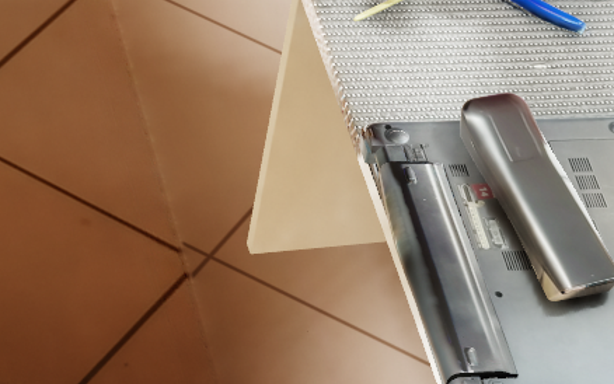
Input: Compute the depth of pixel (583, 367) in camera coordinates.
Output: Maybe 2.08 meters.
Input: Has the blue pliers at (564, 20) got more than 2 meters of space between it and the camera? Answer yes or no.
Output: Yes
Input: Estimate depth: the long dark rounded bar at (519, 156).
Output: Depth: 2.20 meters.
Input: So how far is the long dark rounded bar at (519, 156) from the blue pliers at (564, 20)?
Output: Around 0.25 meters.
Input: If you measured straight from the yellow stick at (360, 16) to pixel (548, 167) with a ruler, what would you get?
Output: It's about 0.27 meters.
